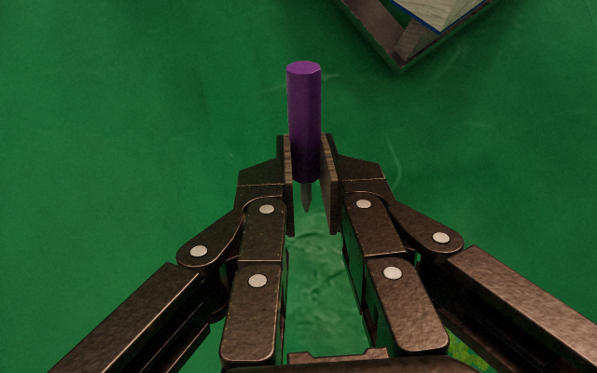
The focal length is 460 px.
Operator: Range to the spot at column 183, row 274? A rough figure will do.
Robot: Its depth is about 10 cm.
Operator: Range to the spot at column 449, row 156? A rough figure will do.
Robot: Its depth is about 31 cm.
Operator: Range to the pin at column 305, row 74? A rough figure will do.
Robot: Its depth is about 14 cm.
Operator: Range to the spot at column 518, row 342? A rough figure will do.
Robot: Its depth is about 9 cm.
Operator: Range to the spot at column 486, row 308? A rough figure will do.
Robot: Its depth is about 10 cm.
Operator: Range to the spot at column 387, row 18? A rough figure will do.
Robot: Its depth is about 31 cm.
